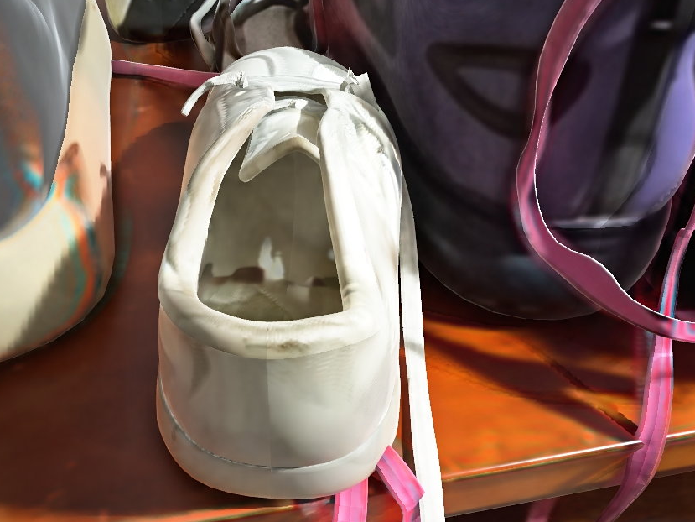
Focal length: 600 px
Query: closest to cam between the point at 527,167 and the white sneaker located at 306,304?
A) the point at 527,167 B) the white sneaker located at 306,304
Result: A)
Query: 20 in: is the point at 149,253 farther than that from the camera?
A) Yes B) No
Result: B)
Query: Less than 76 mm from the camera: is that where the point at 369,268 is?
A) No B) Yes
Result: A)
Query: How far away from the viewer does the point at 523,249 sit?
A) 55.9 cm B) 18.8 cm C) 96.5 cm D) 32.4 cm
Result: B)
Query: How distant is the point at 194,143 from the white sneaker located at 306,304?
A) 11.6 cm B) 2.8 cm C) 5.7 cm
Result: C)
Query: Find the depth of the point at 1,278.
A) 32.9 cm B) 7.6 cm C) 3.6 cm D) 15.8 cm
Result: D)
